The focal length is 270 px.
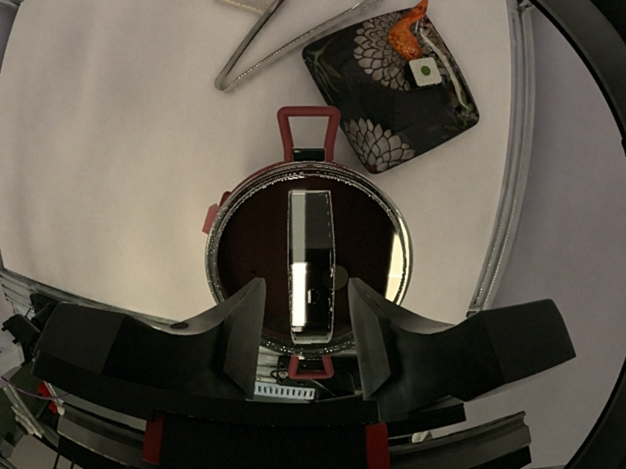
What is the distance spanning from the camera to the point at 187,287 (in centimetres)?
39.0

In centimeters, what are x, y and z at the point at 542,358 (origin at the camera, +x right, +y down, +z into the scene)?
(3.7, 2.0, 2.9)

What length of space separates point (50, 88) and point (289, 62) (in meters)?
0.467

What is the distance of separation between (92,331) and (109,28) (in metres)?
0.527

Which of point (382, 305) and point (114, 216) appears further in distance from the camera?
point (114, 216)

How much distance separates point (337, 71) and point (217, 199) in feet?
0.778

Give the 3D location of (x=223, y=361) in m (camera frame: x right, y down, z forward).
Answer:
(-0.029, 0.041, 0.077)

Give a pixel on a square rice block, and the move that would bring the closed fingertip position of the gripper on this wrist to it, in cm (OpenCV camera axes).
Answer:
(425, 74), offset (14.9, -23.0, 14.2)

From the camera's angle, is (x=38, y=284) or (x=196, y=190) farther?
(x=38, y=284)

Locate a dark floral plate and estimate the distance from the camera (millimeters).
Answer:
(363, 89), 314 millimeters

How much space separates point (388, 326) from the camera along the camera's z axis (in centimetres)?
8.7

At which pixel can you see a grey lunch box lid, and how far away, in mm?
(326, 232), 144 mm

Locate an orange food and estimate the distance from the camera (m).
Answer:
[402,35], 0.278 m

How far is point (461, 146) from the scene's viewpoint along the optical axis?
34.4 cm

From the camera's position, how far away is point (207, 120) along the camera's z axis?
1.065 feet

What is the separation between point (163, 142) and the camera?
32.9cm

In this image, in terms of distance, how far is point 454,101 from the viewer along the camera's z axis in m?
0.313

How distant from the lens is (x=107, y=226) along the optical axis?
0.358 meters

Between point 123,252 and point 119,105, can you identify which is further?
point 123,252

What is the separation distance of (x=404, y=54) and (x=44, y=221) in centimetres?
69.5

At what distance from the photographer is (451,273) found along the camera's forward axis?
0.399m
